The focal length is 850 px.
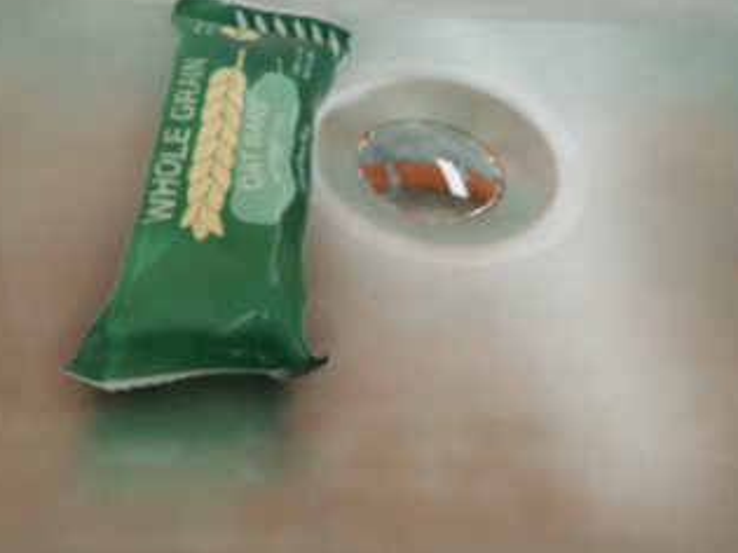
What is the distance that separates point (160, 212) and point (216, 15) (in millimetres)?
88

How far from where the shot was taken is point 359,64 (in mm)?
273

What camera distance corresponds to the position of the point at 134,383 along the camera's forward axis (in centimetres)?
16.2

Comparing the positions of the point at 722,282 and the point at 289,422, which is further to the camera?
the point at 722,282

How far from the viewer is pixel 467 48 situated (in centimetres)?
28.5

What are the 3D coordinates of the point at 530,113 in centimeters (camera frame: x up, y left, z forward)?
(5.1, -5.1, 27.1)

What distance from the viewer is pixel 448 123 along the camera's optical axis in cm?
27.2

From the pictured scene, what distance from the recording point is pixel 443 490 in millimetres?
179

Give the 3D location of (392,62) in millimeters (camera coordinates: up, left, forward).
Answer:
(70, -8, 276)

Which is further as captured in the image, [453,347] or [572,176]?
[572,176]

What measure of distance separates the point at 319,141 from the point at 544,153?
68 mm

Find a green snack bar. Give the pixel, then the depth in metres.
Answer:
(223, 195), 0.188 metres

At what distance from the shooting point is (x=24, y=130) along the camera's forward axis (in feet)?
0.74

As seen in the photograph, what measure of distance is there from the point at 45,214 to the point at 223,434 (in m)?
0.08

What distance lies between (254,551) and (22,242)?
0.09 m

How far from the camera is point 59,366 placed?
181 millimetres

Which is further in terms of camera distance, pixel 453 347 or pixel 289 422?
pixel 453 347

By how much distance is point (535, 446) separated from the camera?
0.19m
